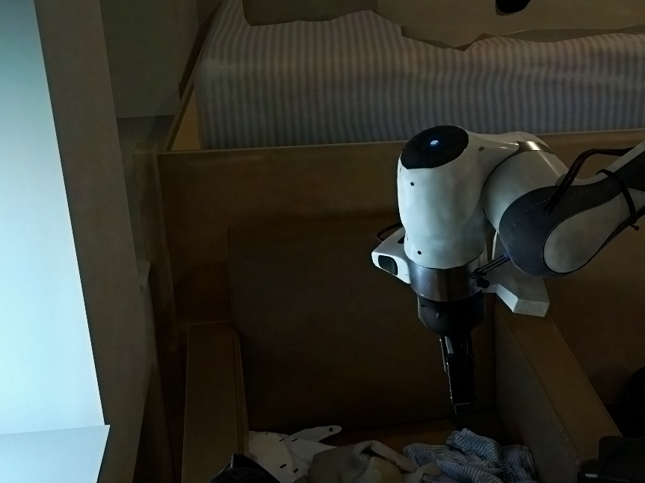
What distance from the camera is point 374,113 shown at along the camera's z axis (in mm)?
2319

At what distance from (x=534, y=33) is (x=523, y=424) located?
84.7 cm

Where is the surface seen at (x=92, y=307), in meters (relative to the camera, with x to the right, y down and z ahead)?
(-0.385, 0.110, 1.775)

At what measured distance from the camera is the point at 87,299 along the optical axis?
5.719ft

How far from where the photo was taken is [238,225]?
7.943 feet

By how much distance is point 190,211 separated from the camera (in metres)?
2.41

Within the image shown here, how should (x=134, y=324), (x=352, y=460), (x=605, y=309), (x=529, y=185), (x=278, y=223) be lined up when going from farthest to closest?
1. (x=605, y=309)
2. (x=278, y=223)
3. (x=134, y=324)
4. (x=352, y=460)
5. (x=529, y=185)

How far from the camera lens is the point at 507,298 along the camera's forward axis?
1128 mm

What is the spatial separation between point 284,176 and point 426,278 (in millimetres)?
1280

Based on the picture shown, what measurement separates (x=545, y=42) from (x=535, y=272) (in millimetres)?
1383

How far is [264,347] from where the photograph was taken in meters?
2.26

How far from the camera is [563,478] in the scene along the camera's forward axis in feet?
6.13

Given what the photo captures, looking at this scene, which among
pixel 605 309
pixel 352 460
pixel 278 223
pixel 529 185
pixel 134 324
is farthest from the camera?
pixel 605 309

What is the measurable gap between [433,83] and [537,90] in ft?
0.74

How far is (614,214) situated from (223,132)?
1426mm

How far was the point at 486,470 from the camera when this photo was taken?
2027mm

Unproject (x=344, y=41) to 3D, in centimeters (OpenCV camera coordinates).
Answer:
(4.9, -45.6, 240.9)

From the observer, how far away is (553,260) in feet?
3.33

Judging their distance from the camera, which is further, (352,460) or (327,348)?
(327,348)

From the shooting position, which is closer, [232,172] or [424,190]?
[424,190]

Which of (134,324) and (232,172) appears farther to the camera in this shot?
(232,172)

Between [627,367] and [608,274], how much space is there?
267 mm

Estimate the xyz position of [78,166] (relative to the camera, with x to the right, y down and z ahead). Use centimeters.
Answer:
(-40.0, -12.4, 173.9)
